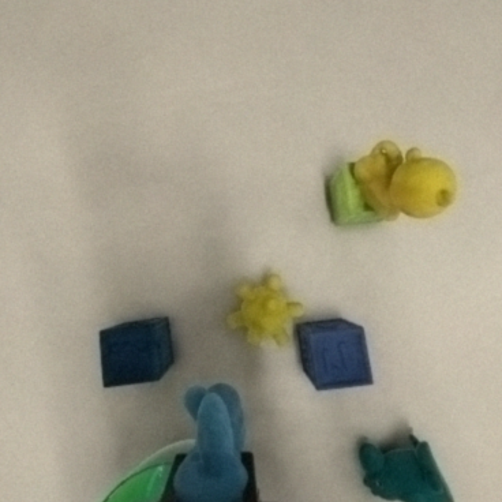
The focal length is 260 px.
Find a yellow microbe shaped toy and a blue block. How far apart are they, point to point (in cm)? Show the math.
Yellow microbe shaped toy: pixel (269, 318), depth ≈ 25.3 cm
Blue block: pixel (332, 345), depth ≈ 25.2 cm
Offset across the image ≈ 6.5 cm
Depth offset = 25.3 - 25.2 = 0.1 cm
Distance = √(offset across the image² + depth offset²) = √(6.5² + 0.1²) = 6.5 cm
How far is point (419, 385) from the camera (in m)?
0.296
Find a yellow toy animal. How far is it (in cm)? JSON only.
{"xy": [396, 182], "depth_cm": 20.8}
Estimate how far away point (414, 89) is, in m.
0.332
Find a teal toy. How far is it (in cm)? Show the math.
Pixel: (414, 475)
Opposite edges: (370, 489), (442, 476)
Size in the image = √((442 - 370)² + (489 - 476)²) = 73 px
Actual size ≈ 7.1 cm
Depth = focal length · actual size / size in the image = 260 · 7.1 / 73 = 25.3 cm
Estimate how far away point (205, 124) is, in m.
0.334
